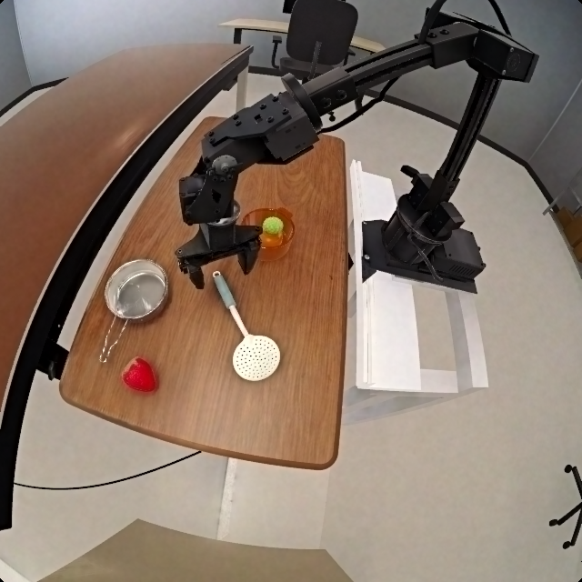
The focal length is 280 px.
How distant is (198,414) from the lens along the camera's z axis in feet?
1.016

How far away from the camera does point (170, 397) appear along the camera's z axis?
31.3cm

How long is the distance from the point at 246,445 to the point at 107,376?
204 mm

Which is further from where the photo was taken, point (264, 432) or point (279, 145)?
point (264, 432)

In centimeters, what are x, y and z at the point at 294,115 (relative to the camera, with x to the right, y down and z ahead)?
(0.2, -11.5, 16.0)

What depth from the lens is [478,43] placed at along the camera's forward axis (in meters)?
0.126

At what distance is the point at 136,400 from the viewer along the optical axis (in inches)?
11.89

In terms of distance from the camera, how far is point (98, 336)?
33.2 cm

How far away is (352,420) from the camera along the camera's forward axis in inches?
33.93

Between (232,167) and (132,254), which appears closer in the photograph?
(232,167)

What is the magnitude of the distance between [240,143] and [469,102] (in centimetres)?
25.3

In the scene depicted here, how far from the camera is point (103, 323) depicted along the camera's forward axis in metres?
0.342

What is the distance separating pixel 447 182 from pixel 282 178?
1.104 ft

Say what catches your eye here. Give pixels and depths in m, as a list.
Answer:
- silver metal pot (135, 285): 0.380 m
- white skimmer (225, 294): 0.378 m
- red strawberry (137, 369): 0.286 m

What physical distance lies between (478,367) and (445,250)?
20.7 cm

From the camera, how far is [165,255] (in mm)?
415

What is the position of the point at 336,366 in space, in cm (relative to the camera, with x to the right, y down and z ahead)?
(6.2, 10.2, 36.9)

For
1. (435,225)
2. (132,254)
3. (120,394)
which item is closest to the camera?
(120,394)
